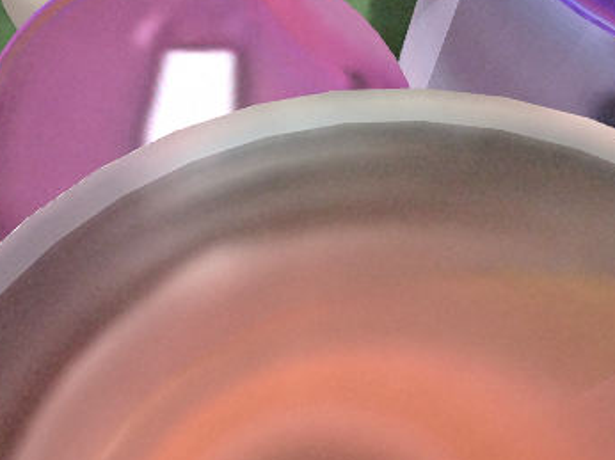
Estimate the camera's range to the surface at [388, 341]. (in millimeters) Around 122 mm.
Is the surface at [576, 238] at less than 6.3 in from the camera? Yes.
